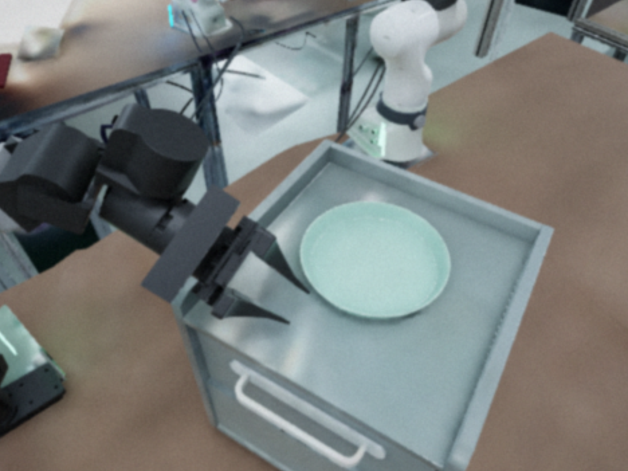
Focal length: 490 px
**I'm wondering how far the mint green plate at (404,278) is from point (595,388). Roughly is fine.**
About 52 cm.

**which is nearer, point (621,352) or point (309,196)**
Point (309,196).

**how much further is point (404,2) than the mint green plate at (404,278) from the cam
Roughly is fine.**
About 43 cm.

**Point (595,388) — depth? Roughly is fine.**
About 86 cm.

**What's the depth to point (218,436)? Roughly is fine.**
About 79 cm.

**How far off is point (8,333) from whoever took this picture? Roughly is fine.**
About 91 cm.

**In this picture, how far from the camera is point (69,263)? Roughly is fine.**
About 103 cm.

